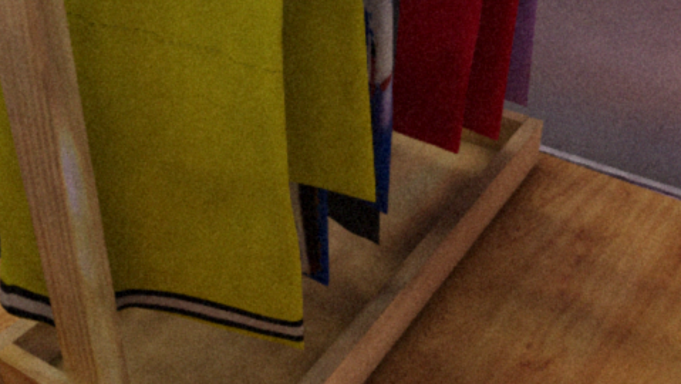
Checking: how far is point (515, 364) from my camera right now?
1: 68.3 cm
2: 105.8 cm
1: 68.3 cm
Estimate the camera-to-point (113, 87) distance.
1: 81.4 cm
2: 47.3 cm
2: 47.3 cm
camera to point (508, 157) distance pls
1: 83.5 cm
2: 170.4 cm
1: 83.5 cm
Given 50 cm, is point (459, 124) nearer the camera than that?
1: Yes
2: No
2: No
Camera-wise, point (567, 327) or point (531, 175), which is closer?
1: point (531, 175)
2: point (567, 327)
2: point (567, 327)
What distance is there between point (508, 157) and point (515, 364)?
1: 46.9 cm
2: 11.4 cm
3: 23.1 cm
3: 23.1 cm
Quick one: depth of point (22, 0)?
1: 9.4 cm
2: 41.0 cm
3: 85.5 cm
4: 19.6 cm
2: 41.0 cm
